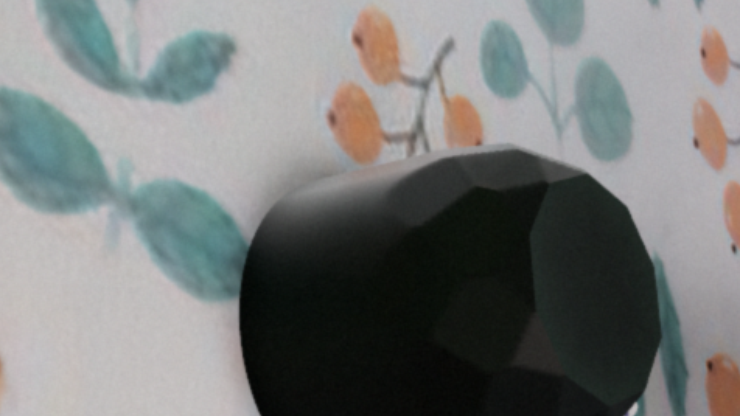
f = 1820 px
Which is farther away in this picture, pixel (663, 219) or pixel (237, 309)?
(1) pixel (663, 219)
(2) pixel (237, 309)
(1) pixel (663, 219)

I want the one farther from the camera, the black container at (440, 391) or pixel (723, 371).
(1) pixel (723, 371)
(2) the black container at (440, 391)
(1) pixel (723, 371)

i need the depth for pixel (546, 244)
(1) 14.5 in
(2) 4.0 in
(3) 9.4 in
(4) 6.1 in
(1) 14.5 in

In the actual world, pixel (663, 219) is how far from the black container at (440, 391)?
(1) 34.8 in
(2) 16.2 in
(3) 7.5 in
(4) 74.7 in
(3) 7.5 in

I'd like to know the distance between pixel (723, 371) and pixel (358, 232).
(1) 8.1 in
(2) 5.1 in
(1) 8.1 in

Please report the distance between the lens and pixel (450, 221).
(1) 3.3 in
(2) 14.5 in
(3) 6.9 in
(2) 14.5 in

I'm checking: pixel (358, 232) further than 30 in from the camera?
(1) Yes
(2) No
(2) No

